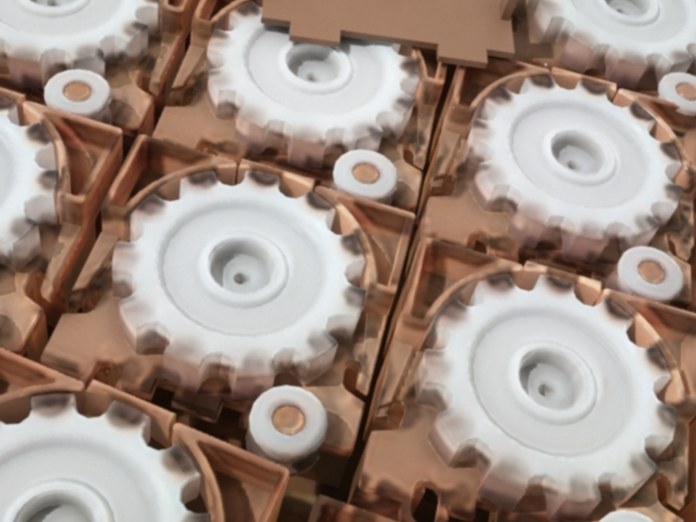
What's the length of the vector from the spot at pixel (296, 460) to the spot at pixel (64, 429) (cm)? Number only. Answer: 3.8
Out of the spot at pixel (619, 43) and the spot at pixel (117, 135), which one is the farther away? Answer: spot at pixel (619, 43)
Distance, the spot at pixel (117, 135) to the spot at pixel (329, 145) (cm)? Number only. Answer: 4.4
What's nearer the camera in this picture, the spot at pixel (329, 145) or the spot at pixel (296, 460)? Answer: spot at pixel (296, 460)
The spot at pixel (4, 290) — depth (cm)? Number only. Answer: 18.8
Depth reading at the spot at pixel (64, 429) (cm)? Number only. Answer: 16.5
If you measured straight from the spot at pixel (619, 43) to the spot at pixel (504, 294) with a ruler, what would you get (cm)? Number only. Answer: 8.4
